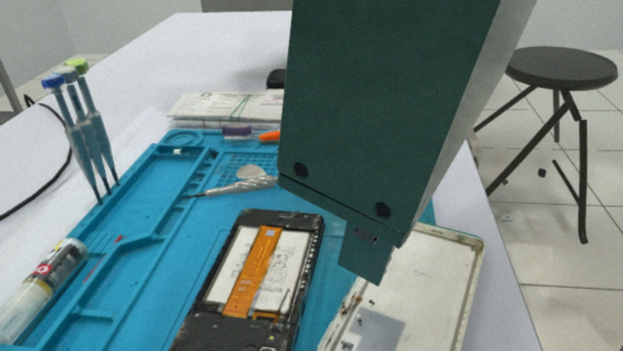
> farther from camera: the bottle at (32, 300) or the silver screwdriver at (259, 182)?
the silver screwdriver
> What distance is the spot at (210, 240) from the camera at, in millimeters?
363 millimetres
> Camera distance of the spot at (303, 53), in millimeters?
107 millimetres
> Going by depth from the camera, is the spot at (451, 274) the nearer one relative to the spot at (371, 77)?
no
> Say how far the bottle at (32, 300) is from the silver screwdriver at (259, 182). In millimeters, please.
199 millimetres
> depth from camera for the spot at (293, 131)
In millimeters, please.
121 millimetres
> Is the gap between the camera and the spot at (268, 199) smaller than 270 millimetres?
no
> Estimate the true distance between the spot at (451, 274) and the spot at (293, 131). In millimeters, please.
237 millimetres
